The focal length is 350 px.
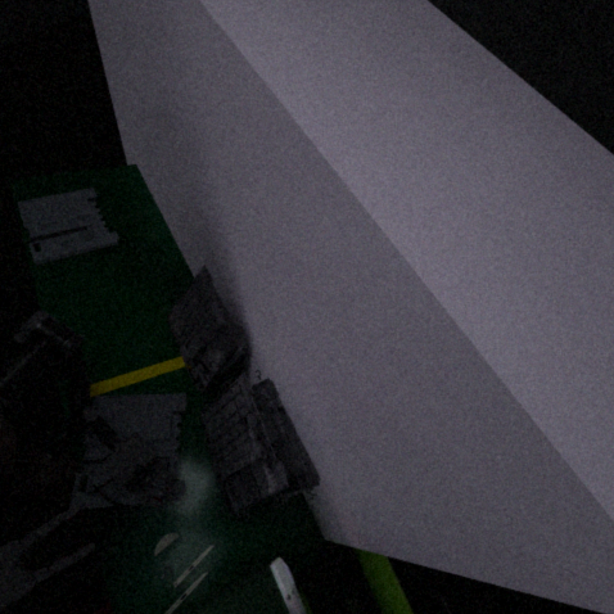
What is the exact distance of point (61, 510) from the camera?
1.64 m

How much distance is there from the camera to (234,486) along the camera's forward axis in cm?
125.2

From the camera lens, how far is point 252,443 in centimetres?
116.8

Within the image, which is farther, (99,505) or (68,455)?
(68,455)

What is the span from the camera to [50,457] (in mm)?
1414

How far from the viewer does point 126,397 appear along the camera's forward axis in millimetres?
1427

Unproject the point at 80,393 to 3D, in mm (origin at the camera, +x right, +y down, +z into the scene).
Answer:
(-828, 316, 1240)

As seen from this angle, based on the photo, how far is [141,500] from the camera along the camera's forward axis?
1209 millimetres

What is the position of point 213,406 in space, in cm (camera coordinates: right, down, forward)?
(-38.5, 40.7, 140.4)

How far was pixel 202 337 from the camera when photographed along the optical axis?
1.44 meters

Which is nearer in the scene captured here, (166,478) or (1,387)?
(1,387)

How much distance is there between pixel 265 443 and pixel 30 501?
1.34 m

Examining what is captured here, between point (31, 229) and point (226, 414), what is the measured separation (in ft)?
4.57

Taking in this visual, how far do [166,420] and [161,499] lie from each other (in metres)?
0.29

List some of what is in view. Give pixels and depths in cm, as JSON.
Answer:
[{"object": "large grey molded panel", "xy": [233, 459], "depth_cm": 125.0}, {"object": "light grey panel", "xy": [62, 210], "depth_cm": 179.8}]

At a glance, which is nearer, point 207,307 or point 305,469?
point 305,469

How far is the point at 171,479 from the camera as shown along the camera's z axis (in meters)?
1.27

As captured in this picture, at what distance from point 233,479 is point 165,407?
1.404 feet
